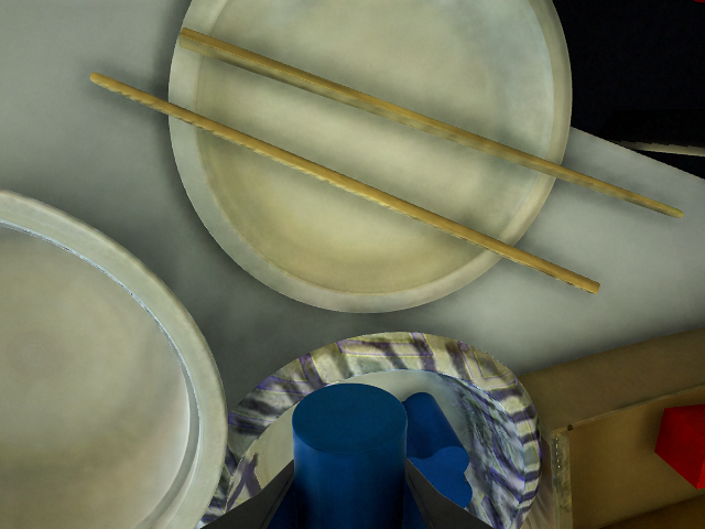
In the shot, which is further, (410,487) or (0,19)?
(0,19)

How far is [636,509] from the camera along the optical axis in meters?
0.280

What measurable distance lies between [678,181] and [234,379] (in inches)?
8.89

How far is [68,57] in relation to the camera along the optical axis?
16.8 cm

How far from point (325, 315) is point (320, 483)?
0.344 ft

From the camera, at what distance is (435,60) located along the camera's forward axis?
18.6 cm

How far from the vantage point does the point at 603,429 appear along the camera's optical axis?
25.7 centimetres

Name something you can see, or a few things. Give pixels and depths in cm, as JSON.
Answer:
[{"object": "blue block", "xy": [358, 430], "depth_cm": 11.5}, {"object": "wooden chopstick", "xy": [300, 79], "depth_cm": 16.1}, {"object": "red block", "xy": [702, 440], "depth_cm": 23.6}]

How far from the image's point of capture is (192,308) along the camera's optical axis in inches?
7.96

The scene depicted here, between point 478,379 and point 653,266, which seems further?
point 653,266

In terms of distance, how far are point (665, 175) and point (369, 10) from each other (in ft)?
0.511

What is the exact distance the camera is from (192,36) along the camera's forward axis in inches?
5.99

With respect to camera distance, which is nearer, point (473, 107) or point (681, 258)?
point (473, 107)

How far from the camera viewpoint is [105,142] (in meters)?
0.178

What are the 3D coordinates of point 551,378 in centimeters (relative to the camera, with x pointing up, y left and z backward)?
(-5.6, -9.7, -23.1)

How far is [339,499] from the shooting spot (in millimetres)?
112

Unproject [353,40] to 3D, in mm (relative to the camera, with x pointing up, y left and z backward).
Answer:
(84, 0, -179)

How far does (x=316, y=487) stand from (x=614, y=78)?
1.113 m
